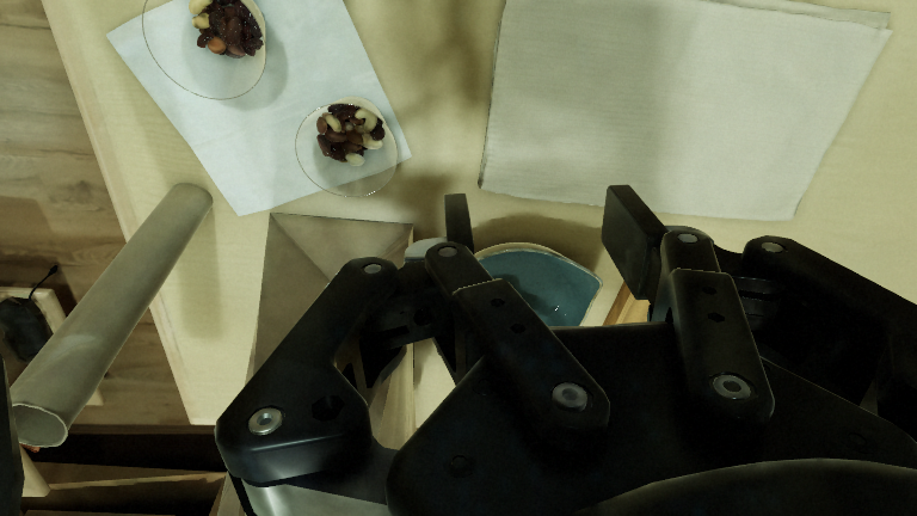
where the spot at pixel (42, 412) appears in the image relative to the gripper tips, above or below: below
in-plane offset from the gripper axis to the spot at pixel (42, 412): left 30.3 cm and down 18.9 cm
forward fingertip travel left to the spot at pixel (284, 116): 34.0 cm
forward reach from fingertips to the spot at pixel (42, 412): 9.7 cm
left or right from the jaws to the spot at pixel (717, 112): right
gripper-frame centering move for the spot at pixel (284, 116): left 17.8 cm and down 5.5 cm
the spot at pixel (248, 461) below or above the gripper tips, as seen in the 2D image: below
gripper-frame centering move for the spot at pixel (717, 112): right 24.8 cm and down 5.6 cm
